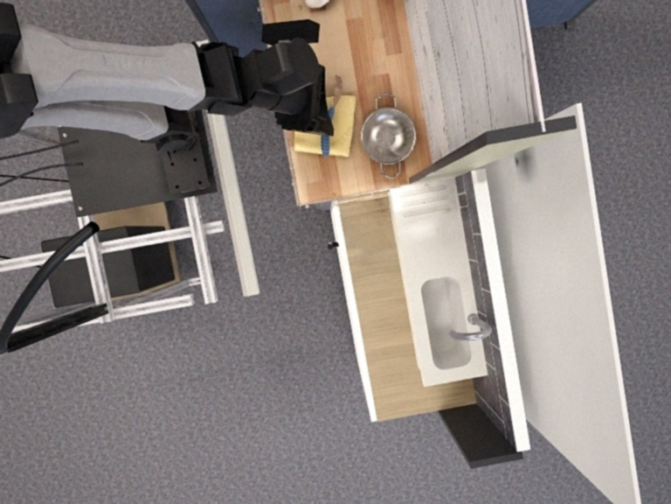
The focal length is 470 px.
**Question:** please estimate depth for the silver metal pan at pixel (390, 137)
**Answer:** 84.1 cm

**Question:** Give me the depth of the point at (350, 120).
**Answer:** 83.1 cm

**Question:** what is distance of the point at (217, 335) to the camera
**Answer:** 146.0 cm

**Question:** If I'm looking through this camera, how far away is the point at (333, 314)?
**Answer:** 146.3 cm

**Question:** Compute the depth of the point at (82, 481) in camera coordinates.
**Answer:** 147.8 cm

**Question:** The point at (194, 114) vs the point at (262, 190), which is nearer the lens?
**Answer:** the point at (194, 114)

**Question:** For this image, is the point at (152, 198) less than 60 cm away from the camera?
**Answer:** no

